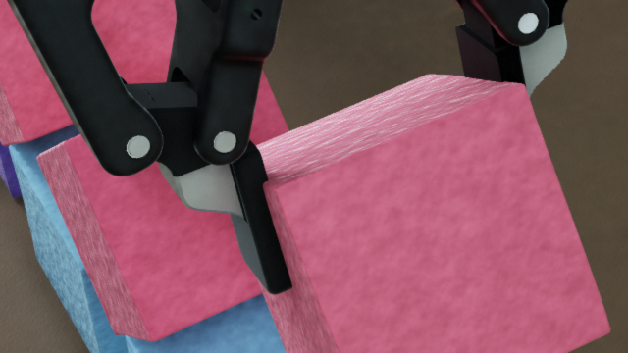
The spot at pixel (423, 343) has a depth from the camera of 36.8 cm.
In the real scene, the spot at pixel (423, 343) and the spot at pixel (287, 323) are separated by 4.8 cm, point to point.
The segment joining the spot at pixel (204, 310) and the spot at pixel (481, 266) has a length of 12.4 cm.
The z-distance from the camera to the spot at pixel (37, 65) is 52.5 cm.
